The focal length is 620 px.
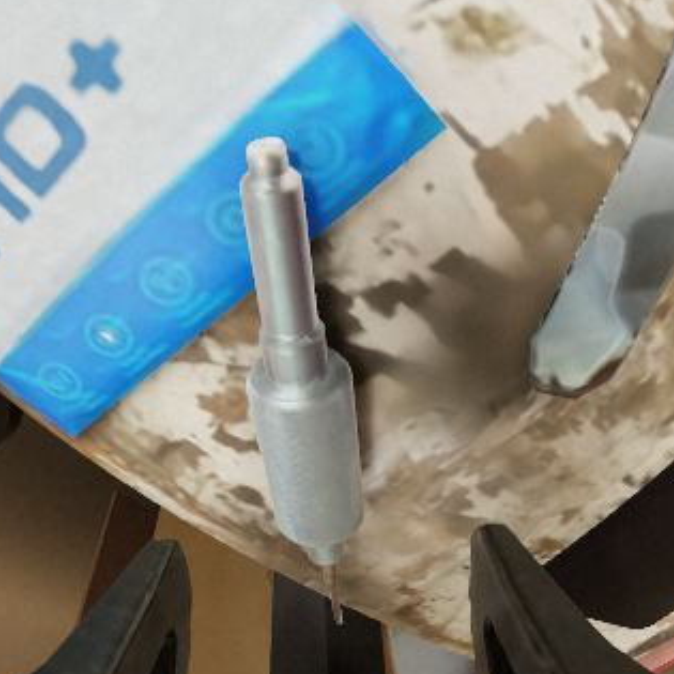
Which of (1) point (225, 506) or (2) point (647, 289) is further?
(1) point (225, 506)

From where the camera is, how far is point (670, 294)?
103mm

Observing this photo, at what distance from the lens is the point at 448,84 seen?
8.1 cm

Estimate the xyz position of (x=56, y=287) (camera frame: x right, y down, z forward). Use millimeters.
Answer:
(-45, -7, 93)

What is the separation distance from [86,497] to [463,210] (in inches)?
51.62

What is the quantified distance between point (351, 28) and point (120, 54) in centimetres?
3.1

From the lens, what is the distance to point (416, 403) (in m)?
0.114

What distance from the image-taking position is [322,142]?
0.266 ft

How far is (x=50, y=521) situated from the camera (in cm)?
128.0

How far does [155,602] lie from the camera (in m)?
0.080

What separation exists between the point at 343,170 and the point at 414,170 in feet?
0.038

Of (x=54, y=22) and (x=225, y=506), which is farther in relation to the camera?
(x=225, y=506)

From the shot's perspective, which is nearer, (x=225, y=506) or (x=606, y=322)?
(x=606, y=322)

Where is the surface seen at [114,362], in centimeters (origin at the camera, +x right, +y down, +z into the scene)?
(-3.7, 0.5, 10.1)

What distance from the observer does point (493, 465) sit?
12.4 centimetres

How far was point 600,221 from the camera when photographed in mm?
93

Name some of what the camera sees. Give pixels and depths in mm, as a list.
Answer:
- grey screwdriver (311, 467): 98 mm

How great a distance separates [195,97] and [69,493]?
1321mm
